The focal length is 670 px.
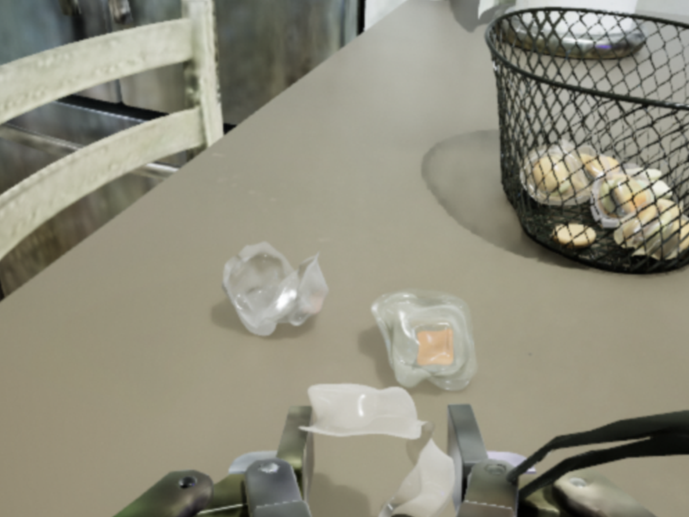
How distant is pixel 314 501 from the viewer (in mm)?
248

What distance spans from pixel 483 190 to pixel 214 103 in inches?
17.25

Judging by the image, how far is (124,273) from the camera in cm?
36.7

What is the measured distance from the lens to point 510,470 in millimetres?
162

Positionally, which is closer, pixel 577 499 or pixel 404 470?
pixel 577 499

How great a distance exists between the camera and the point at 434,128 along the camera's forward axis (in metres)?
0.557

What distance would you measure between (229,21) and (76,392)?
852 millimetres

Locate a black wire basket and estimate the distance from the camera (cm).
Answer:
[670, 264], 37.6 cm

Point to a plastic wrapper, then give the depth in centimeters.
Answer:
(434,322), 28.5 centimeters

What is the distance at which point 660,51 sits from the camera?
784mm

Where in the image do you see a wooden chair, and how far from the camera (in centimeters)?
(124, 153), 72.6 centimeters

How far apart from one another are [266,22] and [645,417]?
985mm

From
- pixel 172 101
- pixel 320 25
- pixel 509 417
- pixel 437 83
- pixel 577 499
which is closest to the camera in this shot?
pixel 577 499

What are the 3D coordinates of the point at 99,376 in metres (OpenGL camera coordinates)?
(-0.108, -0.052, -0.300)

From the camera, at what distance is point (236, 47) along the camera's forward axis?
41.31 inches

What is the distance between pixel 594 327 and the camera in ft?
1.109

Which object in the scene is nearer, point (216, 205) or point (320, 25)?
point (216, 205)

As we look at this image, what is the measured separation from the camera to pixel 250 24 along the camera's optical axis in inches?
40.28

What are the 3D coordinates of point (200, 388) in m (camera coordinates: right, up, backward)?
(-0.062, -0.057, -0.295)

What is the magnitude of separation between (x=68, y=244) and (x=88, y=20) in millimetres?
490

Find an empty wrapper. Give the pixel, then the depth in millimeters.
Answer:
(255, 288), 346 millimeters
